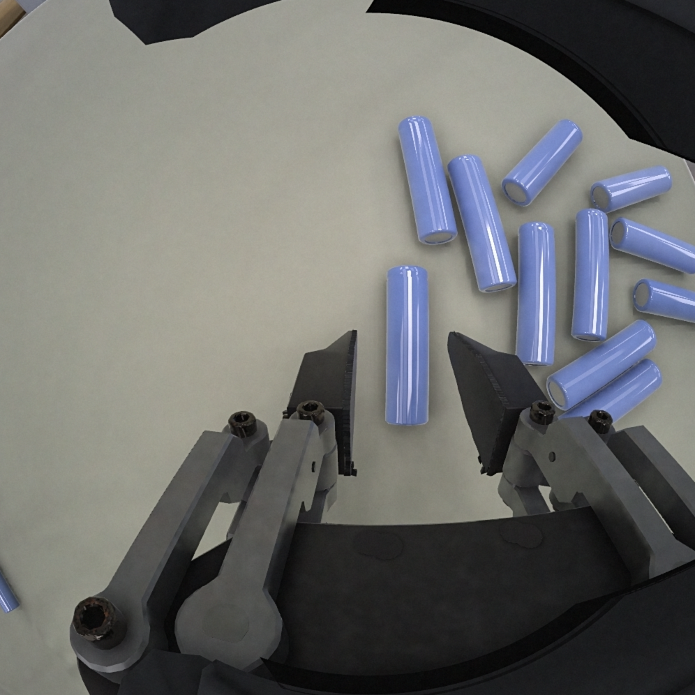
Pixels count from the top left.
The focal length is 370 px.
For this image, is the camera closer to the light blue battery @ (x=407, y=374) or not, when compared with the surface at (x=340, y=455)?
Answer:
Nope.
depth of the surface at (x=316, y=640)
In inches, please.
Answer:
The camera is 1.2 inches from the surface at (x=316, y=640).
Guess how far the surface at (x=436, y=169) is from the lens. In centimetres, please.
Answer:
Approximately 15.0 centimetres.
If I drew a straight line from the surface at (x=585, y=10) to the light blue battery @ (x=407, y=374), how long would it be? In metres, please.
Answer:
Around 0.137 metres.
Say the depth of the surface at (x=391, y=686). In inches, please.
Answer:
It's roughly 0.4 inches from the lens.
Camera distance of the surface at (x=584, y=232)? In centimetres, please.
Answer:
Approximately 14.7 centimetres.
